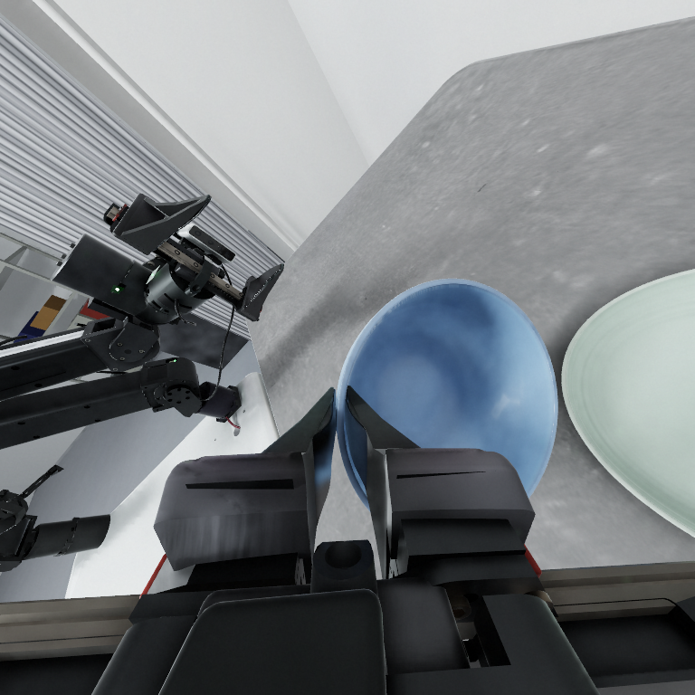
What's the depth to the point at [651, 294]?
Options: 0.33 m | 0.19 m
0.19 m
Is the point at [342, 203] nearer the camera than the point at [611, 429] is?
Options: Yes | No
No
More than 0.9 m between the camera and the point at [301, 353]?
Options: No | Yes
No
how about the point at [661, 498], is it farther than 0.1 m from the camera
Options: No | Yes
Yes
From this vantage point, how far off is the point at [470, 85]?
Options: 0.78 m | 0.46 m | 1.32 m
0.46 m
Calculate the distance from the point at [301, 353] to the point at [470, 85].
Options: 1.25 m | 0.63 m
0.63 m
